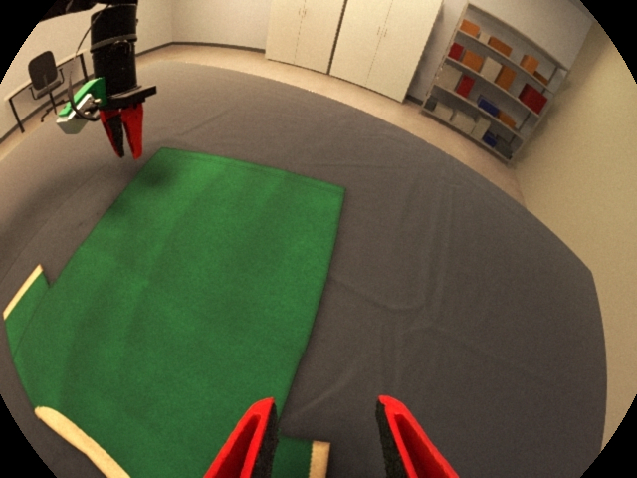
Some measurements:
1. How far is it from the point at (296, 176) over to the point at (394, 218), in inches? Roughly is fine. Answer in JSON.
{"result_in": 6}
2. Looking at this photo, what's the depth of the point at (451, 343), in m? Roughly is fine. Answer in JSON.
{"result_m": 0.24}
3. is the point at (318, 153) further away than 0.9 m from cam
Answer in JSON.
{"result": false}
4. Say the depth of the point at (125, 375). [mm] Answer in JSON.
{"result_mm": 153}
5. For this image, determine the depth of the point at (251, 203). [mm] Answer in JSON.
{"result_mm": 296}
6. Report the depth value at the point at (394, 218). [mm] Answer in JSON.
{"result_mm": 336}
